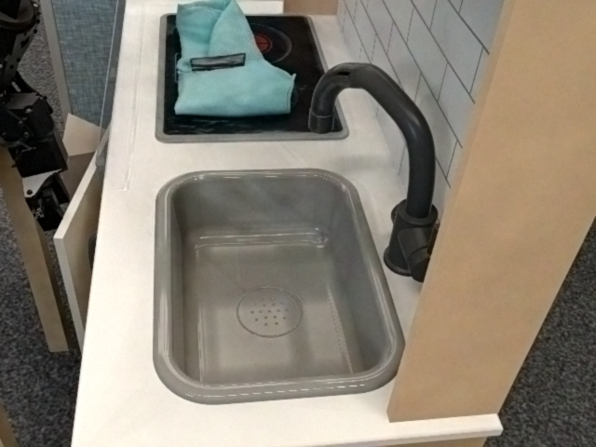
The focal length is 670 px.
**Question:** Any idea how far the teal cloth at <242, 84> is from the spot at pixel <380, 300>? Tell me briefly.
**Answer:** My estimate is 28.7 centimetres.

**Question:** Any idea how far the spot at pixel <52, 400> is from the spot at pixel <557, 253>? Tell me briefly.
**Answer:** My estimate is 89.2 centimetres.

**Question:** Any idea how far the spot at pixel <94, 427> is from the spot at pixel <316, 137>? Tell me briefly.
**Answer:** My estimate is 36.1 centimetres.

